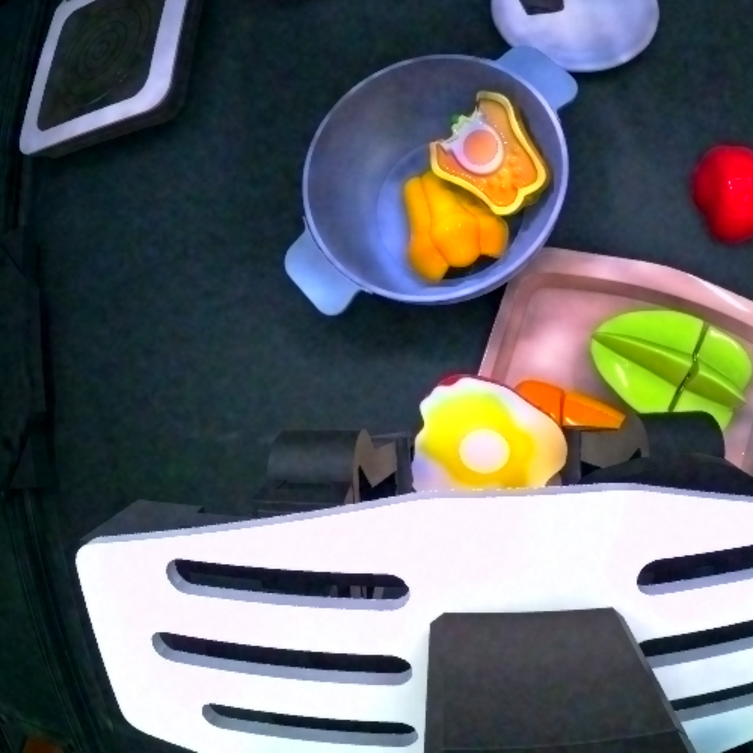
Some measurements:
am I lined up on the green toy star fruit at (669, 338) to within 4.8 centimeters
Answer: no
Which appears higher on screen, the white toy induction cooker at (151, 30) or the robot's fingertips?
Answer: the white toy induction cooker at (151, 30)
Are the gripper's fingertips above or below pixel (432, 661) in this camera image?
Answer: above
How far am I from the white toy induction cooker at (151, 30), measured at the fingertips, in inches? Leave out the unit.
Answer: 13.5
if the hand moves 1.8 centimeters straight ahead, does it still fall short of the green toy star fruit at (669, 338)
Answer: yes
